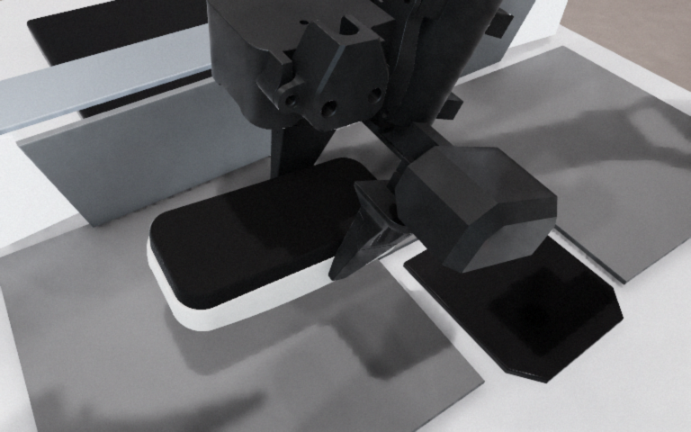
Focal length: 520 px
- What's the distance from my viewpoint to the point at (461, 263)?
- 18 centimetres
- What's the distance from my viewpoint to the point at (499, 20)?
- 21 centimetres
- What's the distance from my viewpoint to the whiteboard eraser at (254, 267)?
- 24 centimetres
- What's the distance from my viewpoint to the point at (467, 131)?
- 46 centimetres
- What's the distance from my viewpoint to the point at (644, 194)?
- 42 centimetres
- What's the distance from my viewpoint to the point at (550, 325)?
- 33 centimetres
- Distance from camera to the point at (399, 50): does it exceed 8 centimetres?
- yes
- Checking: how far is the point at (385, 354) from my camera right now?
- 31 centimetres
